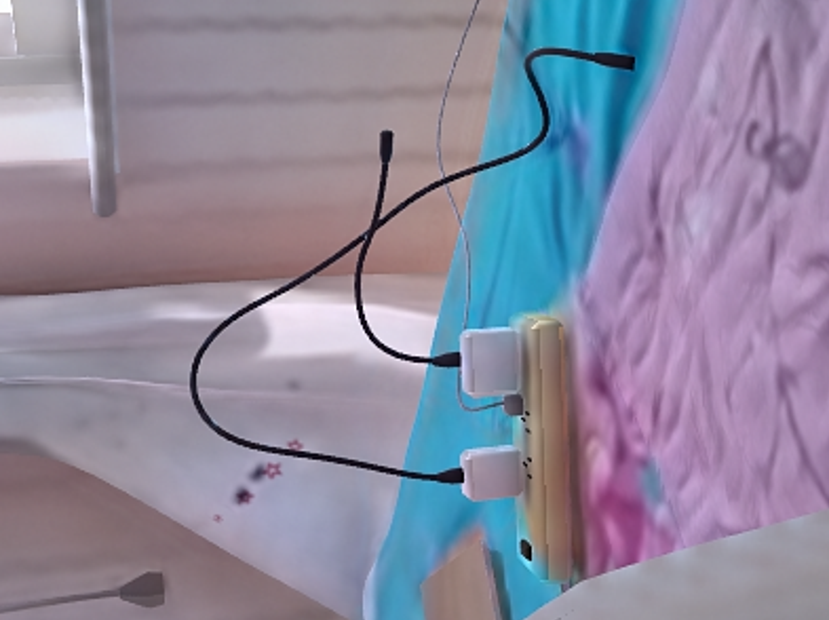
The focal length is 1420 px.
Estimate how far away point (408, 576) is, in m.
1.517
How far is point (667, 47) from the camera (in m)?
0.760
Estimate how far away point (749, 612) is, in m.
0.139
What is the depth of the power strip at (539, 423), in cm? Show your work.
Real size: about 18.6 cm
Endpoints: (536, 312), (545, 583)
Apparent size = sqrt((545 - 536)^2 + (583 - 312)^2) = 271 px
Distance = focal length * real size / apparent size = 1420 * 18.6 / 271 = 97.5 cm
